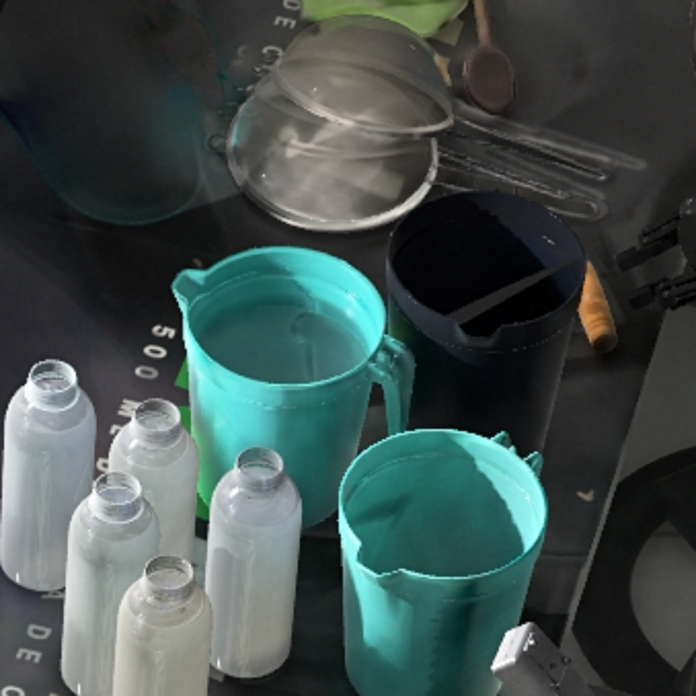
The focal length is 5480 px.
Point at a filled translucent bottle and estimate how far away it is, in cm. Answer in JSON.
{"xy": [237, 569], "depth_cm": 404.5}
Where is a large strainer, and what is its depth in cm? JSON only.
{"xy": [288, 146], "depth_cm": 449.9}
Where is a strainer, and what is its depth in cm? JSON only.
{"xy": [354, 85], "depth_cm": 450.5}
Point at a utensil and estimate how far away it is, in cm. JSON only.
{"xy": [598, 331], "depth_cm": 441.1}
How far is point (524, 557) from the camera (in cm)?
400.4
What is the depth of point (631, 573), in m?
5.134
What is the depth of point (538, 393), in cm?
424.3
